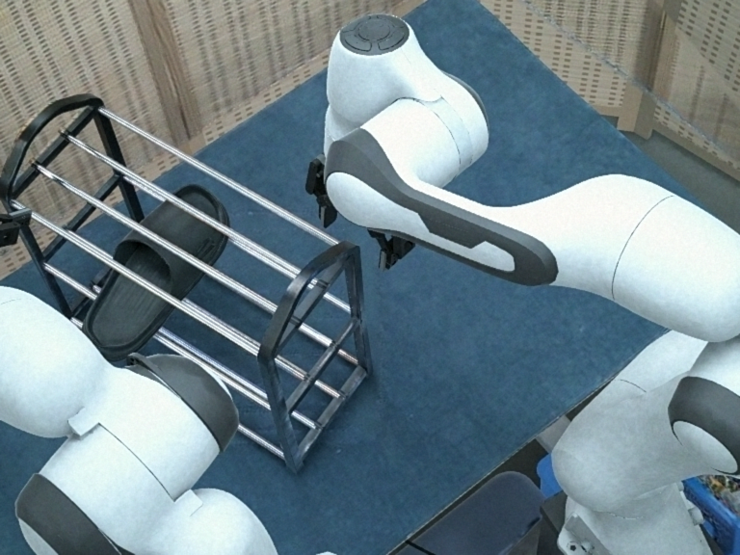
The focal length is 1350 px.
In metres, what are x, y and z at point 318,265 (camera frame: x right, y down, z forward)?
(-0.060, -0.014, 1.578)

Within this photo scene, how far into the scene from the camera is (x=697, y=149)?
2893 mm

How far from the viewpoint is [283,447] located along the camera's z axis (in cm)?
181.9

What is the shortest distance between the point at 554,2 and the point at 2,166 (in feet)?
3.675

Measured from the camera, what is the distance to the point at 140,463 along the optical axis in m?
1.161

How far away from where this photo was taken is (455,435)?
1.912 meters

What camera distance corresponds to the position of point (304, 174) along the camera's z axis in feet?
7.020

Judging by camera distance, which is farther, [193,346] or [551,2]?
[551,2]

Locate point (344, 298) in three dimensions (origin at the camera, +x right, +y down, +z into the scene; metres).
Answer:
(-0.038, 0.031, 2.028)

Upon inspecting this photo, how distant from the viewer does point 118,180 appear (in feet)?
6.342

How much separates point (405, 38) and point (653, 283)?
1.157 feet

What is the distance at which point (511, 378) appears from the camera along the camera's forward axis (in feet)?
6.394

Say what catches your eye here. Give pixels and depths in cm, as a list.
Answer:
- shoe rack [277, 406]: 168.6 cm

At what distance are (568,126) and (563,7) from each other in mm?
623

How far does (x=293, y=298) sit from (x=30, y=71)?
1055 millimetres

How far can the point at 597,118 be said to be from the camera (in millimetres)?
2158

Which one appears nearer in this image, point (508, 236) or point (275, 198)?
point (508, 236)

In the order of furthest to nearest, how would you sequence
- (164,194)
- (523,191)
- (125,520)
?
1. (523,191)
2. (164,194)
3. (125,520)
